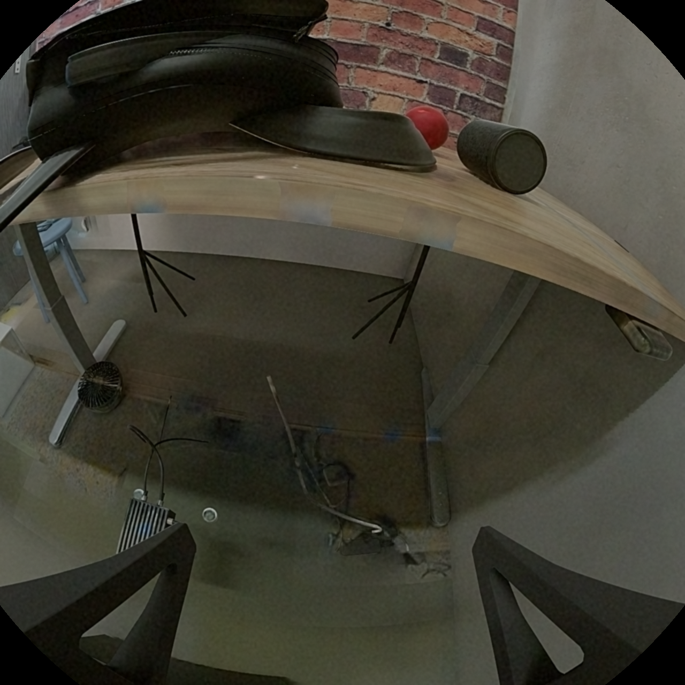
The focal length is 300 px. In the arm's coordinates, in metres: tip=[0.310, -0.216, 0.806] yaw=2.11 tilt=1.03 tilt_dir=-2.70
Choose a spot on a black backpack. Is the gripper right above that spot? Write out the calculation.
Black backpack: pixel (178, 77)
Going straight down, the gripper lands at: (294, 573)
Gap right in the picture ≈ -0.117 m
Gap up in the picture ≈ 0.177 m
Picture right, in the arm's axes = (cos(yaw), sin(yaw)) = (cos(2.11), sin(2.11)) = (-0.513, 0.858)
Picture up, in the arm's axes = (-sin(yaw), cos(yaw)) = (-0.858, -0.513)
Move = gap right × picture right + gap up × picture up = -0.117 × (-0.513, 0.858) + 0.177 × (-0.858, -0.513) = (-0.092, -0.191) m
Goal = tip + move = (0.310, -0.216) + (-0.092, -0.191) = (0.218, -0.407) m
Length of the move = √((-0.092)² + (-0.191)²) = 0.212 m
Lined up (within 0.02 m)? 0.212 ≥ 0.02, so no
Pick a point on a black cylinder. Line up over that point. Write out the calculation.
Black cylinder: pixel (525, 154)
Going straight down, the gripper lands at: (294, 573)
Gap right in the picture ≈ 0.184 m
Gap up in the picture ≈ 0.299 m
Picture right, in the arm's axes = (cos(yaw), sin(yaw)) = (cos(2.11), sin(2.11)) = (-0.513, 0.858)
Picture up, in the arm's axes = (-sin(yaw), cos(yaw)) = (-0.858, -0.513)
Move = gap right × picture right + gap up × picture up = 0.184 × (-0.513, 0.858) + 0.299 × (-0.858, -0.513) = (-0.351, 0.004) m
Goal = tip + move = (0.310, -0.216) + (-0.351, 0.004) = (-0.041, -0.212) m
Length of the move = √((-0.351)² + 0.004²) = 0.351 m
Lined up before the move (within 0.02 m)? 0.351 ≥ 0.02, so no
